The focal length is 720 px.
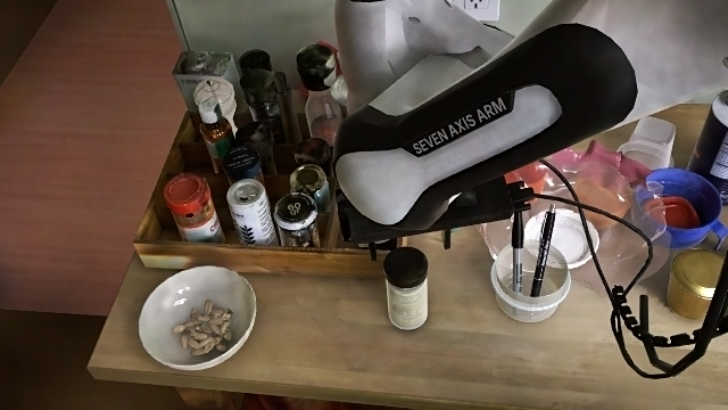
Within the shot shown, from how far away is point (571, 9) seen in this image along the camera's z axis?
355mm

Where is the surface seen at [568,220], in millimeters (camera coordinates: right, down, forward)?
(278, 21, 981)

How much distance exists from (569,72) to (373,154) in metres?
0.16

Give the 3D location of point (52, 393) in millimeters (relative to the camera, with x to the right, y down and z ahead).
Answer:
(-817, 494, 1894)

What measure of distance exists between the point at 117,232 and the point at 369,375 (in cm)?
157.5

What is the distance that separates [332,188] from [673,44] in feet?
2.36

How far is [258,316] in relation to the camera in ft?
3.06

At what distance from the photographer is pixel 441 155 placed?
443 millimetres

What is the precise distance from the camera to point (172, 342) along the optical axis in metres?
0.90

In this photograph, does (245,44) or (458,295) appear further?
(245,44)

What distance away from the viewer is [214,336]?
35.85 inches

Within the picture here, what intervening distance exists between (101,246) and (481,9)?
156.5cm

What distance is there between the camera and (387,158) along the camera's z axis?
476 millimetres

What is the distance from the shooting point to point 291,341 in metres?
0.91

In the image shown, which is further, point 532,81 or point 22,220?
point 22,220

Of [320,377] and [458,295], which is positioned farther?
[458,295]

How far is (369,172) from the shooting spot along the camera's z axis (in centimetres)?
49.1
